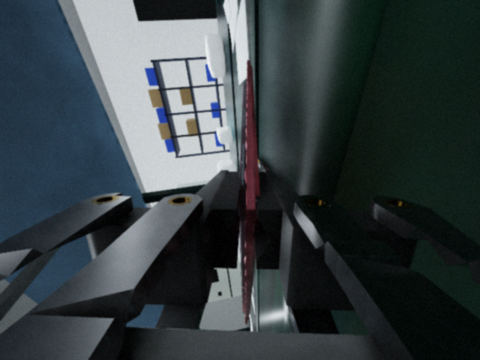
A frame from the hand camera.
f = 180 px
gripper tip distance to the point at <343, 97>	11.9 cm
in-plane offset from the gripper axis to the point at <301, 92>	Right by 6.5 cm, up by 7.8 cm
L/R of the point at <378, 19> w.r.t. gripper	Right
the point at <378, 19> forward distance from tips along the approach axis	3.5 cm
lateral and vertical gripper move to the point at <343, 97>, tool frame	Right by 8.0 cm, up by 6.1 cm
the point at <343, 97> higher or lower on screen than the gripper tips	Higher
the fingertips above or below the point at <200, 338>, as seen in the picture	Above
